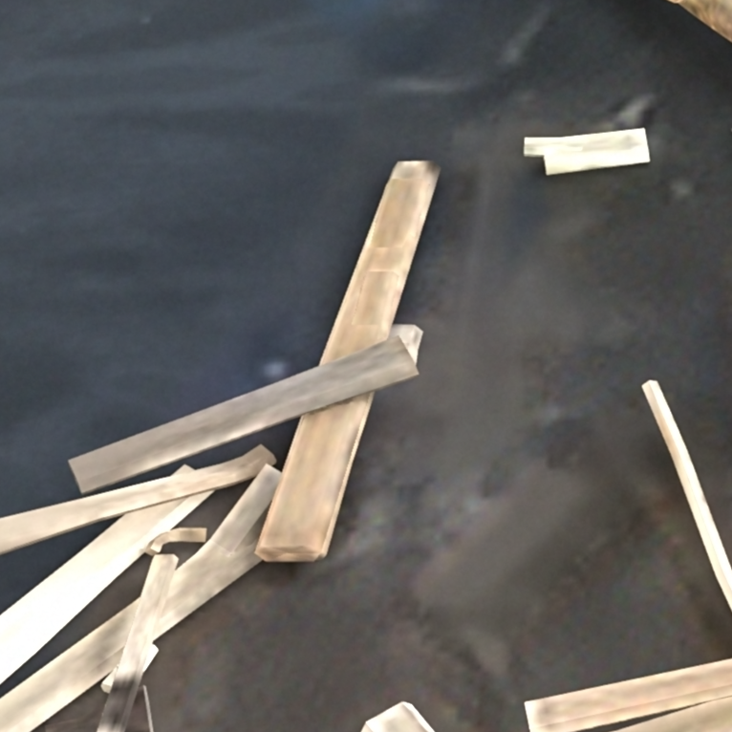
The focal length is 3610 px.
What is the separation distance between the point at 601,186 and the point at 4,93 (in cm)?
11.9

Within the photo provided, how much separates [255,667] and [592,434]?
2.58 inches

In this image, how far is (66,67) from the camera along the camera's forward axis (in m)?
0.65

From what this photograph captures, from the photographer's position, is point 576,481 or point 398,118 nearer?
point 576,481

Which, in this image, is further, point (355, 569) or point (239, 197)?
point (239, 197)

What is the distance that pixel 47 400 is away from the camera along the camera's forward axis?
0.59 metres

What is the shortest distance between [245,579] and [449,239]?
0.262 ft

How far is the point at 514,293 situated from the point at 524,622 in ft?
0.24

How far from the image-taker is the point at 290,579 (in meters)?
0.55

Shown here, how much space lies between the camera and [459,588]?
53.6 centimetres

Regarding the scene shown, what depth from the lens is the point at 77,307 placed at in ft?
1.98

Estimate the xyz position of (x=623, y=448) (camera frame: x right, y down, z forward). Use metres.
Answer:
(0.039, 0.013, 0.552)

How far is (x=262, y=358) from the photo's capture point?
58.4cm

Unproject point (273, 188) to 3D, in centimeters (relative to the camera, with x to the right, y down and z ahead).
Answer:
(-1.6, -3.0, 61.6)

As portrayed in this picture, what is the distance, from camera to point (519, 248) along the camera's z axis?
59.1 centimetres

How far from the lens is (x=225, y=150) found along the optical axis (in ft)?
2.06

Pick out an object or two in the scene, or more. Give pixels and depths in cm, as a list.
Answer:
- offcut strip [297,520]: 53.9 cm

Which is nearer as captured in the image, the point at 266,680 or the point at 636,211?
the point at 266,680
